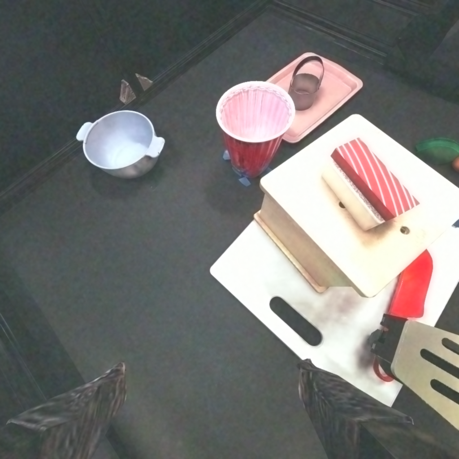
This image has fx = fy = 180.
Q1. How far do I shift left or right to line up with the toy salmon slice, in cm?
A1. 12.5 right

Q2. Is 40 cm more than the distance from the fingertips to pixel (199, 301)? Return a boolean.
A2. true

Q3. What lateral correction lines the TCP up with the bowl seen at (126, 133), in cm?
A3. 19.3 left

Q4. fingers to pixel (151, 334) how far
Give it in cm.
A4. 23.7

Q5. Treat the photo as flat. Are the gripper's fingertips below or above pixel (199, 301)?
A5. below

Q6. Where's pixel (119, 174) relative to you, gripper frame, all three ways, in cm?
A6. 17.8 left, then 11.0 up, then 25.0 forward

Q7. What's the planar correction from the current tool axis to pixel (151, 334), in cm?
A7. 10.6 left, then 12.3 down

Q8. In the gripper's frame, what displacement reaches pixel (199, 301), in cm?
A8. 3.8 left, then 8.1 down, then 18.9 forward

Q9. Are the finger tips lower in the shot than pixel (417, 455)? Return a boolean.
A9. false

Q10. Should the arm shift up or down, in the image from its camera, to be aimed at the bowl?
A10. up

